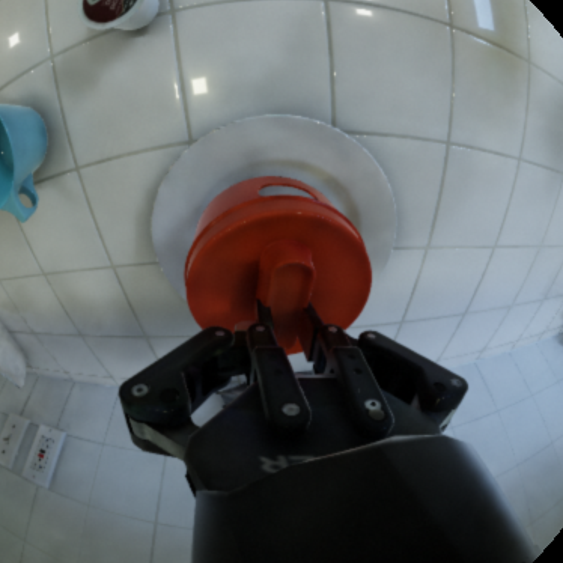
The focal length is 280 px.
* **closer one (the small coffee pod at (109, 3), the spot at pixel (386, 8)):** The small coffee pod at (109, 3)
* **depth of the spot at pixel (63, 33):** 4 inches
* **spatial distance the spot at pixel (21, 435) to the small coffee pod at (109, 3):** 24 inches
